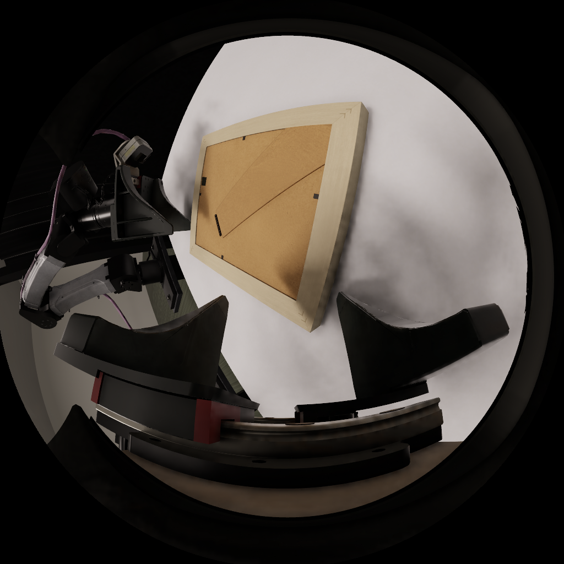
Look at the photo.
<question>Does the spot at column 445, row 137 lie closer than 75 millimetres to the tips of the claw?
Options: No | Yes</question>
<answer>No</answer>
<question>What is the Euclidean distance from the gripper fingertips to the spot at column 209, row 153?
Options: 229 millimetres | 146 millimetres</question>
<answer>229 millimetres</answer>
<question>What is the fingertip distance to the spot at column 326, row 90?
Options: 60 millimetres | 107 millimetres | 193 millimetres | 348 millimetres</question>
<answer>193 millimetres</answer>
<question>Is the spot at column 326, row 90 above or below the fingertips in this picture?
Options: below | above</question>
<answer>above</answer>
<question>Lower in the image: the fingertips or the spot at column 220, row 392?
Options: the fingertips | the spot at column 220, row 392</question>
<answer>the spot at column 220, row 392</answer>
